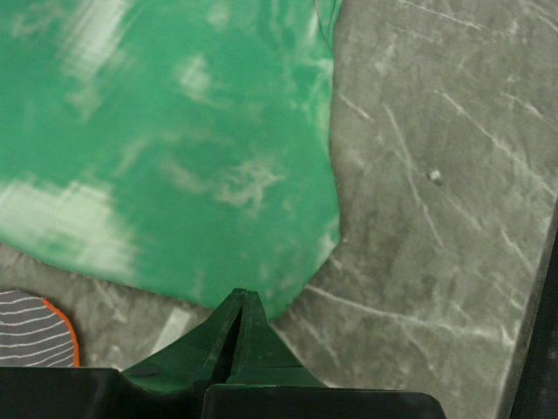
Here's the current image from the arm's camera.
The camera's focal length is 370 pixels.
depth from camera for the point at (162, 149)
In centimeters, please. 21 centimeters
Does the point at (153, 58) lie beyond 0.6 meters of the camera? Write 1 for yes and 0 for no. 0
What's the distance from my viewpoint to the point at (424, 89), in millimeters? 242 millimeters
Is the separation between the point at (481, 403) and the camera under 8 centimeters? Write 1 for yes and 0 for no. 0
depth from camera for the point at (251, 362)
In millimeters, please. 79 millimeters
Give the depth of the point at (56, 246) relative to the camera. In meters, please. 0.20 meters
